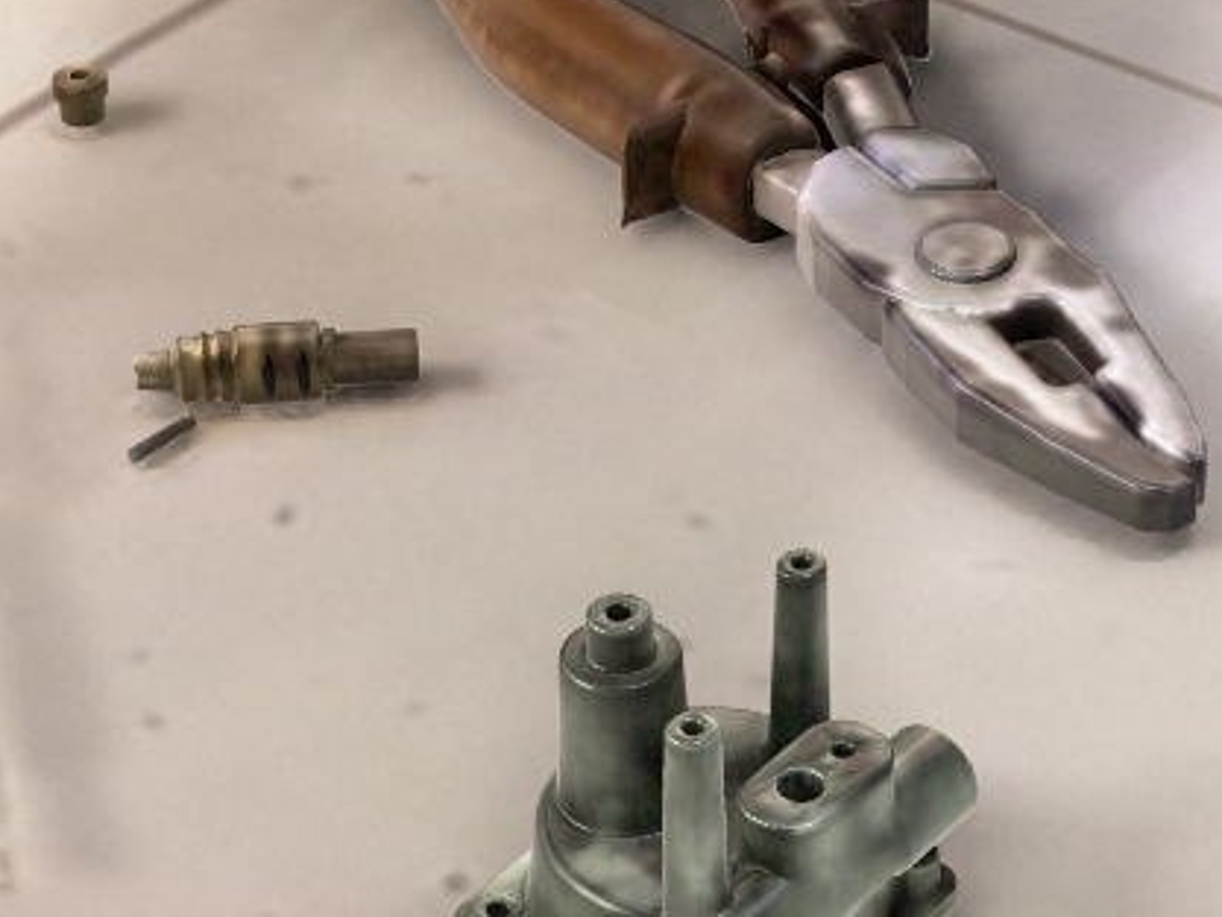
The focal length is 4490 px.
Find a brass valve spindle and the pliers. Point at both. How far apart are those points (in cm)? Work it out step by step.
Brass valve spindle: at (241, 364), depth ≈ 55.5 cm
Pliers: at (1097, 411), depth ≈ 53.4 cm
Gap across the image ≈ 10.3 cm
Depth gap = 55.5 - 53.4 = 2.1 cm
Total distance = sqrt(gap across the image^2 + depth gap^2) = sqrt(10.3^2 + 2.1^2) = 10.5 cm
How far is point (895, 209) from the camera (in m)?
0.57
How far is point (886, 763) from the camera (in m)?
0.46
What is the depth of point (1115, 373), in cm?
53.9
